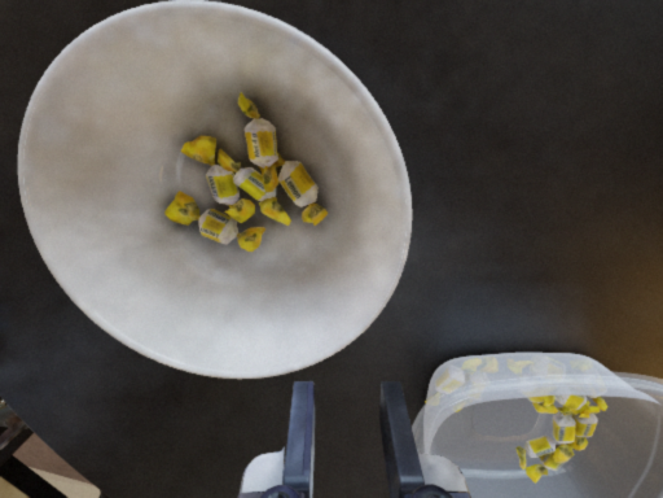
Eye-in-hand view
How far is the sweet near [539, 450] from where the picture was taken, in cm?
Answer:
Roughly 26.9 centimeters from the viewpoint.
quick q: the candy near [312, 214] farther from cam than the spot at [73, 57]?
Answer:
yes
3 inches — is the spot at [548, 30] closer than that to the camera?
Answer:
no
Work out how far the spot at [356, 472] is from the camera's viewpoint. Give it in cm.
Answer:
Estimated at 31.1 centimeters.
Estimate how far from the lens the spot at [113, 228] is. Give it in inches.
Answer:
I'd say 7.0 inches.
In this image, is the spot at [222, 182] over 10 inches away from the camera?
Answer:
no
